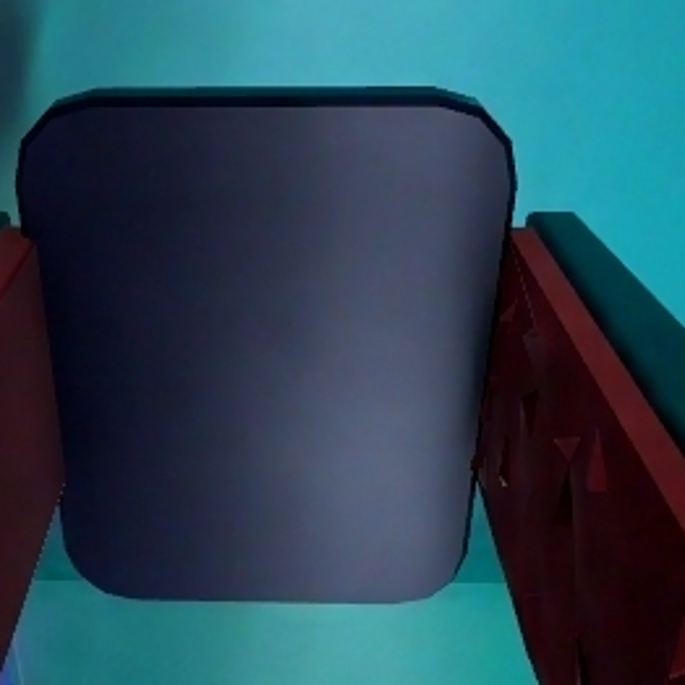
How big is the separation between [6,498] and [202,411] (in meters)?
0.019

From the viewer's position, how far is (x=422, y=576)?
84mm

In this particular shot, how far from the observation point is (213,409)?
0.076 m

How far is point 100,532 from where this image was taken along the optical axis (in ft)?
0.265

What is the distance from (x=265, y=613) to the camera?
28.5 cm

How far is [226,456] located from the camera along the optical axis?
78 millimetres

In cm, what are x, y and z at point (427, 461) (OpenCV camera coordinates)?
(0.7, 1.0, 7.9)

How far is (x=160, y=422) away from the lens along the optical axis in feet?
0.249

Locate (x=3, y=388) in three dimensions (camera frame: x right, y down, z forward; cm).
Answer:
(-2.2, 0.3, 6.0)

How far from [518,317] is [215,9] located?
0.532 feet

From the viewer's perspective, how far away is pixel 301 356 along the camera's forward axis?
74mm

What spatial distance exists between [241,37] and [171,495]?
0.503 feet

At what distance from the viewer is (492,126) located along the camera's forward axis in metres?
0.067

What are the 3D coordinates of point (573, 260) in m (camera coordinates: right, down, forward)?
(0.015, -0.005, 0.066)

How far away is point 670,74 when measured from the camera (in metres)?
0.221
